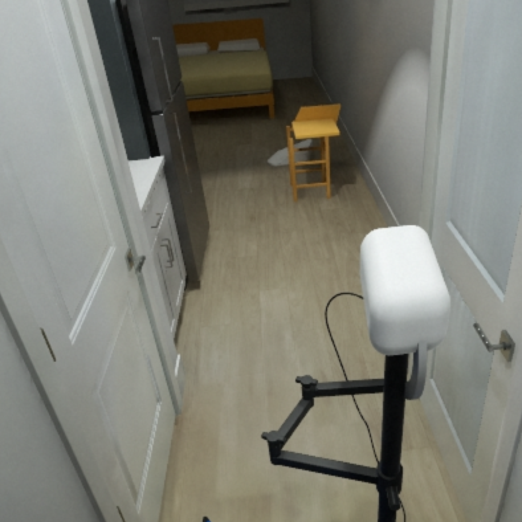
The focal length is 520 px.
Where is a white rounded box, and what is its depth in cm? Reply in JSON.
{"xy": [415, 317], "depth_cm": 61.6}
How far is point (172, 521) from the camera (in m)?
2.077
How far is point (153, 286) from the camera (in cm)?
229.7
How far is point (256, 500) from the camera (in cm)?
213.5
